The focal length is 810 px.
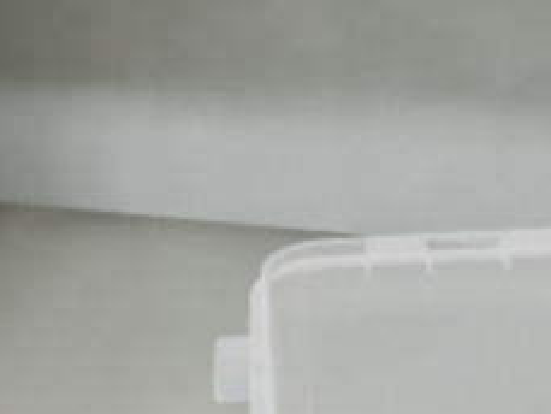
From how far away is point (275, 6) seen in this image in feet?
1.304

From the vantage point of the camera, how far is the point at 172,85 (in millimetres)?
428

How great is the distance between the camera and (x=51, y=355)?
0.321 meters

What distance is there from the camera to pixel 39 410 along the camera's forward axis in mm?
286

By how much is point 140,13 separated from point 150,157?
7.5 centimetres

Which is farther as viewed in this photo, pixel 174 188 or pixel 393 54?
pixel 174 188

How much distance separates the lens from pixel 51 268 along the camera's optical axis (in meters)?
0.397

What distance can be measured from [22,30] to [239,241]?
163 mm

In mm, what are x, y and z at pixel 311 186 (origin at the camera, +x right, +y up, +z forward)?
(19, 10, 421)

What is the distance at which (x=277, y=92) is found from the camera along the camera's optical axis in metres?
0.411

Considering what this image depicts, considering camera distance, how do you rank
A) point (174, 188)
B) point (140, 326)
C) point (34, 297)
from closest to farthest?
point (140, 326) < point (34, 297) < point (174, 188)

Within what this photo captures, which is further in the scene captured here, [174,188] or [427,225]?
[174,188]

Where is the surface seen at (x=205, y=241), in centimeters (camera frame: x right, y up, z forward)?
(-3.6, -1.8, 42.0)

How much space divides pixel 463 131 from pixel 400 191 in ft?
0.144

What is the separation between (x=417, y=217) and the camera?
40.9 cm

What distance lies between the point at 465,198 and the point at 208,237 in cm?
13.4

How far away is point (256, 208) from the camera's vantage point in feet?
1.429

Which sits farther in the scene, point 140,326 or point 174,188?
point 174,188

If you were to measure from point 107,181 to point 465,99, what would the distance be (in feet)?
0.664

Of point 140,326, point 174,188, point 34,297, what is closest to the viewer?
point 140,326

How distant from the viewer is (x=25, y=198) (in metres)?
0.481

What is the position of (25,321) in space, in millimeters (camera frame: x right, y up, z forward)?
(-106, -49, 348)

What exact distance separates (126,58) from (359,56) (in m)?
0.124
